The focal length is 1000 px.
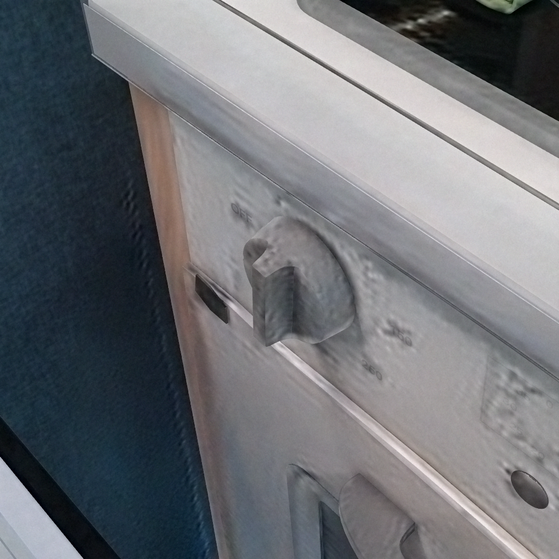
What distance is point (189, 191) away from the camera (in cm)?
36.8

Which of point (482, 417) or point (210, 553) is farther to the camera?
point (210, 553)

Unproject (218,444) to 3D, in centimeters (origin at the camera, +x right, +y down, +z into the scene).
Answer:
(-3.0, 8.1, 49.1)

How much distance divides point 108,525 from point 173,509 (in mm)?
63

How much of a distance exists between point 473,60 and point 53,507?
0.169m

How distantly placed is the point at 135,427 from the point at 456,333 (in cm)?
45.4

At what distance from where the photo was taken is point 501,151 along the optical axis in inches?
10.56

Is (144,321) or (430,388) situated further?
(144,321)

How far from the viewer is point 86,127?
544 mm

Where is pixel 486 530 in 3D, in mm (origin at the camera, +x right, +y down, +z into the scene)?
(66, 80, 320)

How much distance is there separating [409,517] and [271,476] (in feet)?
0.353

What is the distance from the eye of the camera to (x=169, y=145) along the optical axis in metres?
0.361

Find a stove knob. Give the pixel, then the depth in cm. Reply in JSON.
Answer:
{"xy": [310, 296], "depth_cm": 31.0}

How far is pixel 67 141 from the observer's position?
0.540 meters

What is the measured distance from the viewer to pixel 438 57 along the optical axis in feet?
0.956

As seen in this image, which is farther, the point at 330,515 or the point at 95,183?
the point at 95,183

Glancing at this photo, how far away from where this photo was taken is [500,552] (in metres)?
0.320

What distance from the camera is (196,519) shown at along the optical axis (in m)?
0.811
